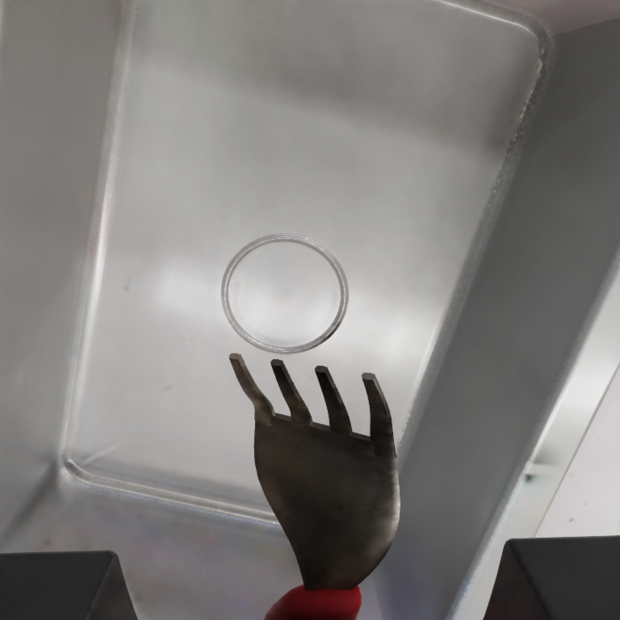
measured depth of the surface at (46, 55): 15.6cm
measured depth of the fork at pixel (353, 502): 11.0cm
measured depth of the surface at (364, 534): 11.1cm
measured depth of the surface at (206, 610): 22.2cm
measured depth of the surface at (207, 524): 25.7cm
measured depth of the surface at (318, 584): 11.7cm
